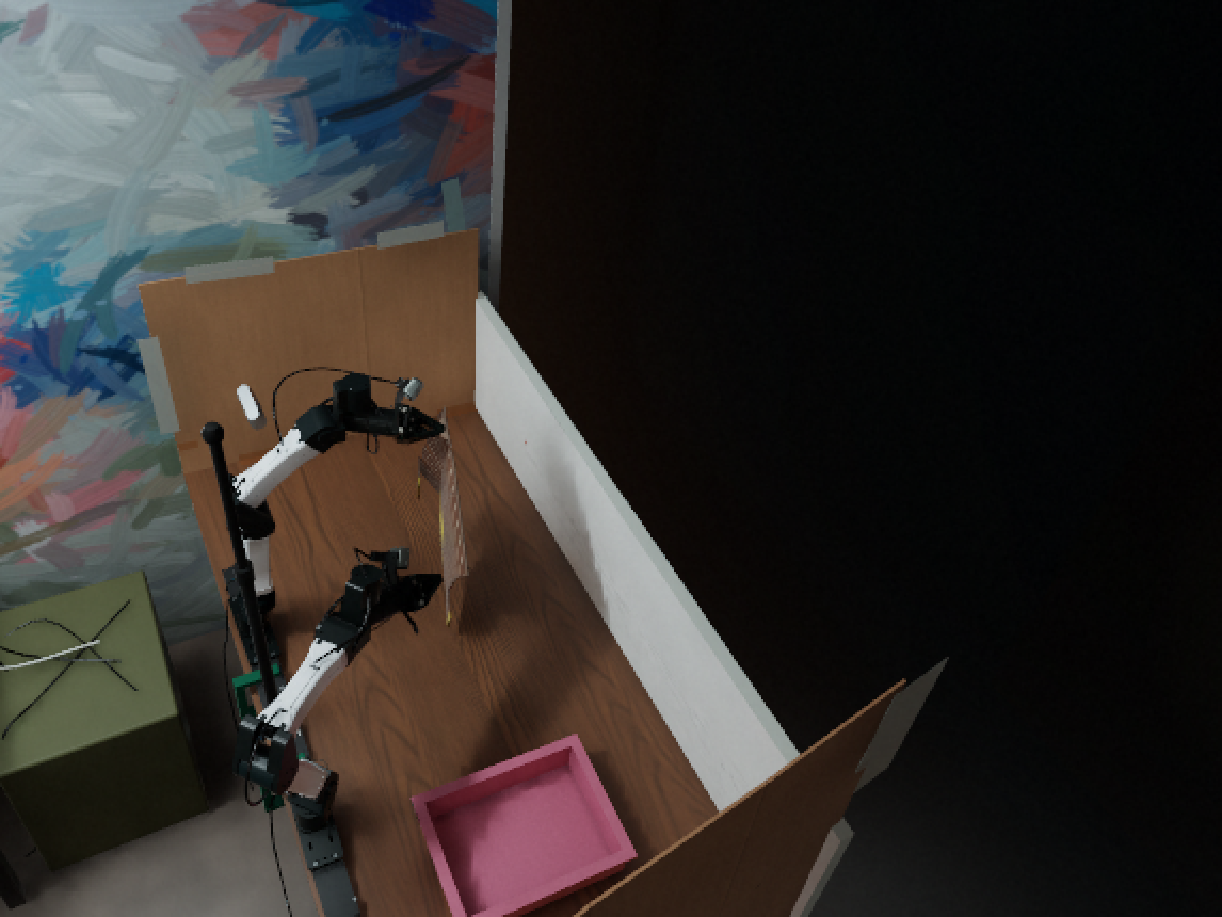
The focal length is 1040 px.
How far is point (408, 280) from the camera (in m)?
2.68
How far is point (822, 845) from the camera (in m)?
1.82
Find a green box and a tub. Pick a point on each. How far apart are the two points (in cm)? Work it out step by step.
Green box: at (105, 745), depth ≈ 244.7 cm
Tub: at (572, 830), depth ≈ 212.4 cm
Difference across the image ≈ 111.0 cm
Depth difference = 244.7 − 212.4 = 32.3 cm
Distance = √(difference across the image² + depth difference²) = √(111.0² + 32.3²) = 115.6 cm
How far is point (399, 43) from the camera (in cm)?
230.7
